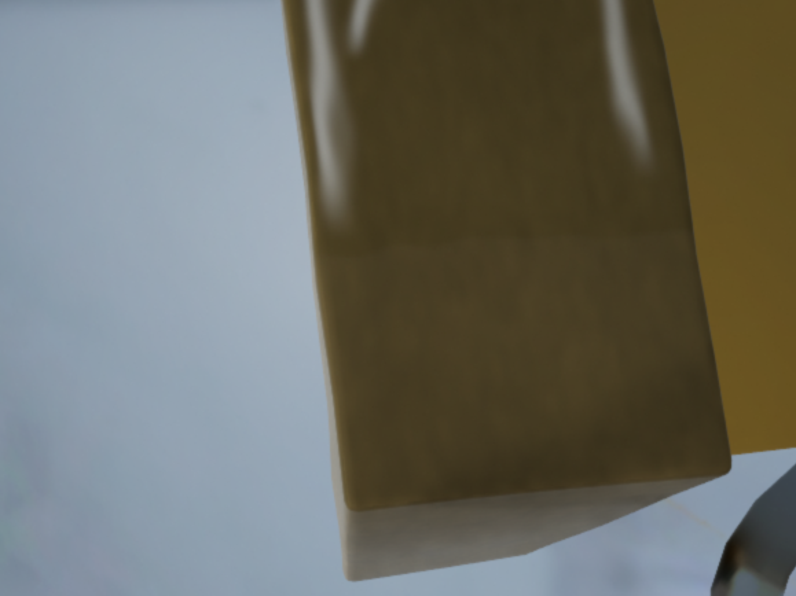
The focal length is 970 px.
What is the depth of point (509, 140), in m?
0.16
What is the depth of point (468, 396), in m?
0.15
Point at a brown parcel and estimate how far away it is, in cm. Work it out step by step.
Position in the image: (501, 427)
Opposite edges: (312, 289), (695, 242)
Size in the image = √((695 - 312)² + (289 - 242)²) = 386 px
True size ≈ 6.2 cm
Distance from the camera = focal length × true size / size in the image = 970 × 6.2 / 386 = 15.6 cm
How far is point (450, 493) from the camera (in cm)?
14.6
